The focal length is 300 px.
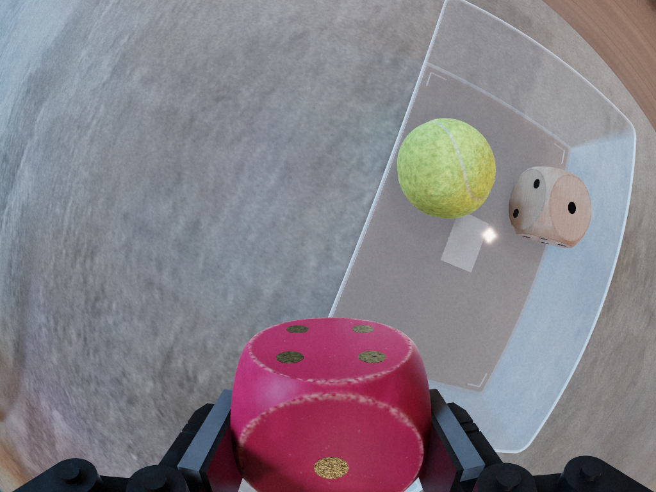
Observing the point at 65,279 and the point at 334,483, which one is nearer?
the point at 334,483

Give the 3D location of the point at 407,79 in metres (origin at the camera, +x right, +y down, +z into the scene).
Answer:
(0.061, -0.127, 0.201)

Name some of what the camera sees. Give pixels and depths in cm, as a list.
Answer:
- red die [325,387]: 5.9 cm
- yellow green tennis ball [462,167]: 14.5 cm
- wooden beige die [563,211]: 15.7 cm

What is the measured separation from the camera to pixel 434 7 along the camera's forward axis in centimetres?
19.4

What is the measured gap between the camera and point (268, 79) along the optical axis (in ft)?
0.662

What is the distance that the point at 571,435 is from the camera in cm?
23.0

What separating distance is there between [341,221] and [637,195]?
0.337 meters

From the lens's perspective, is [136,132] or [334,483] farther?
[136,132]

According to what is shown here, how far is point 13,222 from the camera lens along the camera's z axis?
0.693 ft

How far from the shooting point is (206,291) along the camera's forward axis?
0.706ft

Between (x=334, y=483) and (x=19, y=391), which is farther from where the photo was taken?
(x=19, y=391)

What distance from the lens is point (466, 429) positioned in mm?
62

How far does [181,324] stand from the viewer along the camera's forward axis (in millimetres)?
218

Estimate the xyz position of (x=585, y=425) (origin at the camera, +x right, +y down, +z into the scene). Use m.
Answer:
(0.317, 0.221, 0.229)

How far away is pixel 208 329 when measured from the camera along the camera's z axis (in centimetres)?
21.8

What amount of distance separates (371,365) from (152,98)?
0.839 feet

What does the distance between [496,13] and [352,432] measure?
0.331 metres

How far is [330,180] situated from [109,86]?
226 millimetres
